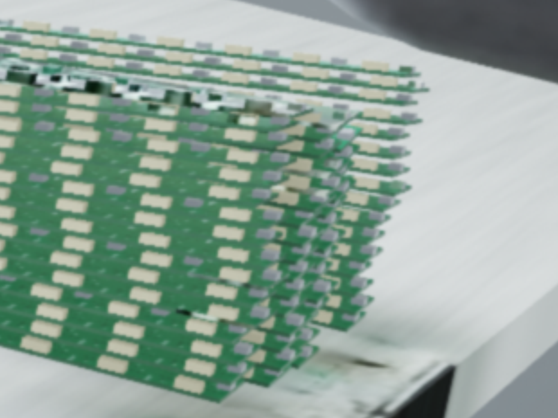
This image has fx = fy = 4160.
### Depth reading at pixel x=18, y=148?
113.8 cm

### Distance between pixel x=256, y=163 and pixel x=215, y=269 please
3.5 cm

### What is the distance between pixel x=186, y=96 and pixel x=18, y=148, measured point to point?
5.0 cm

